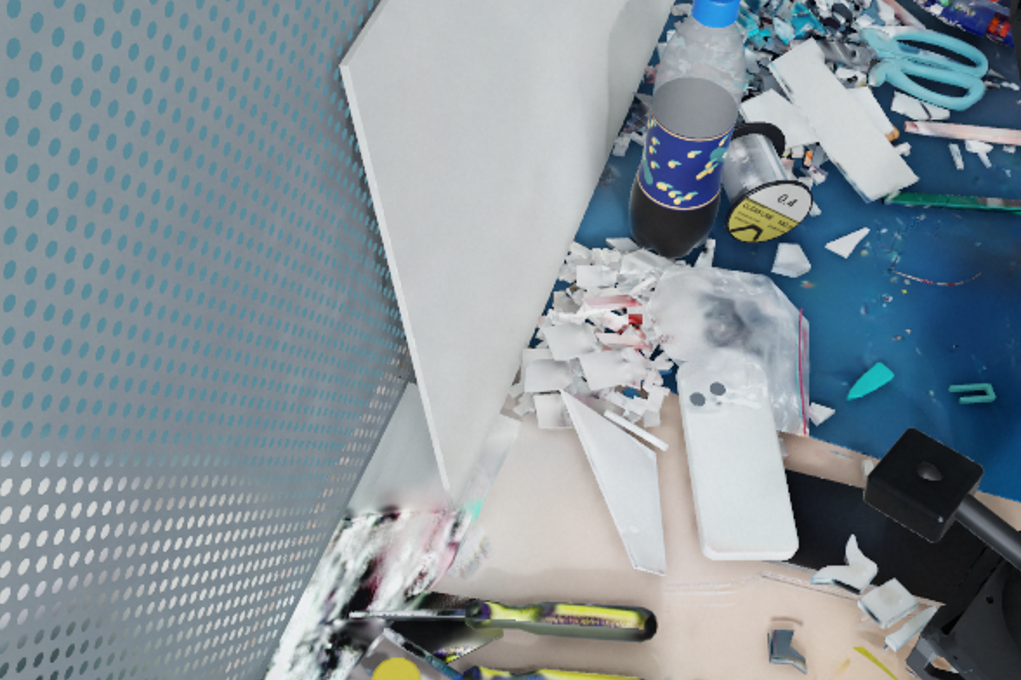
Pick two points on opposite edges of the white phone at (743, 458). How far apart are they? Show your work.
Physical span ~ 6.4 cm
Edges: (689, 467), (780, 453)
Apparent span = sqrt((780 - 689)**2 + (467 - 453)**2) = 92 px
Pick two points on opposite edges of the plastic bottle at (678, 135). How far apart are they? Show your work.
Physical span ~ 5.7 cm
Edges: (647, 129), (729, 146)
Apparent span = sqrt((729 - 647)**2 + (146 - 129)**2) = 84 px
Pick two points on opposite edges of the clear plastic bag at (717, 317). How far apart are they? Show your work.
Physical span ~ 12.7 cm
Edges: (659, 280), (808, 377)
Apparent span = sqrt((808 - 659)**2 + (377 - 280)**2) = 178 px
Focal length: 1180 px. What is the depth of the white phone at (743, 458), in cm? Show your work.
Depth = focal length * physical span / apparent span = 1180 * 6.4 / 92 = 82.1 cm
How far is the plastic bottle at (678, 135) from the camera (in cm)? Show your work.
Depth = focal length * physical span / apparent span = 1180 * 5.7 / 84 = 80.1 cm
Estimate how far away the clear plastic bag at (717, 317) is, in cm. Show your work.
Depth = focal length * physical span / apparent span = 1180 * 12.7 / 178 = 84.2 cm
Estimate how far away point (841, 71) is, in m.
1.00
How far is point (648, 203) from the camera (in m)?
0.86
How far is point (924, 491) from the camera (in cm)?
56.5
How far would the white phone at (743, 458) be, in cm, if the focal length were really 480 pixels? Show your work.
Depth = focal length * physical span / apparent span = 480 * 6.4 / 92 = 33.4 cm
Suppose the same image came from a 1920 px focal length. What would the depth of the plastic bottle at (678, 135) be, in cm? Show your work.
Depth = focal length * physical span / apparent span = 1920 * 5.7 / 84 = 130.3 cm
